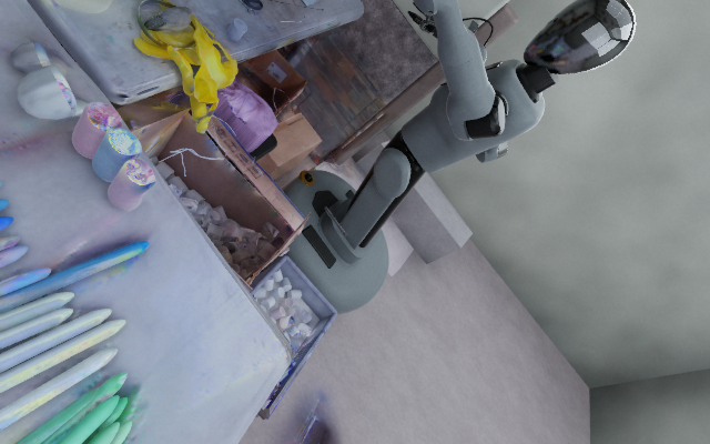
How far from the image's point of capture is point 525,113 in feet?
3.548

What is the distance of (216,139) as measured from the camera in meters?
1.084

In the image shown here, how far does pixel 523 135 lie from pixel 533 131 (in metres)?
0.060

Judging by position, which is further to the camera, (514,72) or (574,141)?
(574,141)

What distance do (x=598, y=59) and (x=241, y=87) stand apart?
93.8 centimetres

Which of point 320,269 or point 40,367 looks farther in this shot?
point 320,269

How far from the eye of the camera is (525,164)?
2.562m

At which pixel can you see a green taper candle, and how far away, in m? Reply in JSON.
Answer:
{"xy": [118, 410], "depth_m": 0.567}

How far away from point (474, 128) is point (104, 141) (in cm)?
77.9

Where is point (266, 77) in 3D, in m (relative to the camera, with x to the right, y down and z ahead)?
(-0.363, -0.597, 1.719)

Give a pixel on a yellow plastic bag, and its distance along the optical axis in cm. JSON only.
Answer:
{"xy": [222, 78], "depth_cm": 98.3}

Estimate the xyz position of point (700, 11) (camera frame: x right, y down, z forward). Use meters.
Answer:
(1.559, -0.949, 1.882)

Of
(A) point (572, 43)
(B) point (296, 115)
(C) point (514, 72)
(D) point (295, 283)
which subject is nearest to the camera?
(A) point (572, 43)

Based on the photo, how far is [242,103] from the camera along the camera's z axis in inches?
46.00

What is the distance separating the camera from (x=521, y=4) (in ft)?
7.052

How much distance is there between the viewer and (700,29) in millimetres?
1913

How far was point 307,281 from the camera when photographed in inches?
57.74

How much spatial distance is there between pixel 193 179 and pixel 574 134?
2.099m

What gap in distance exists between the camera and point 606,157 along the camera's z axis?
2351 millimetres
